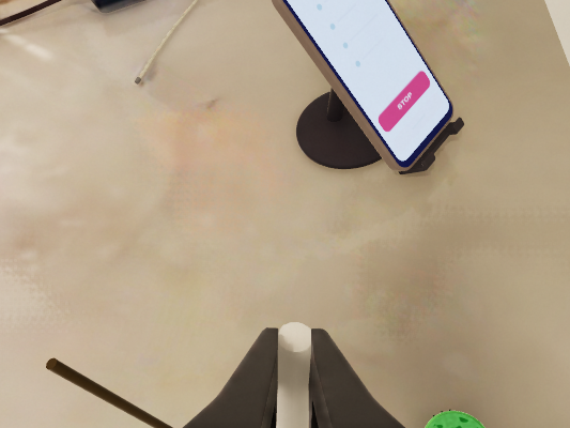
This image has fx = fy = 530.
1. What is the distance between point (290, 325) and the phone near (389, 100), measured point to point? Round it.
32 cm.
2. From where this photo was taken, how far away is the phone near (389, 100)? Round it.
40 cm.
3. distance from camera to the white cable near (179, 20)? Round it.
63 cm.
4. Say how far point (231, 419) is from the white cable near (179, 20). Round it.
62 cm.
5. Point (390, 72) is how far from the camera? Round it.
40 cm.
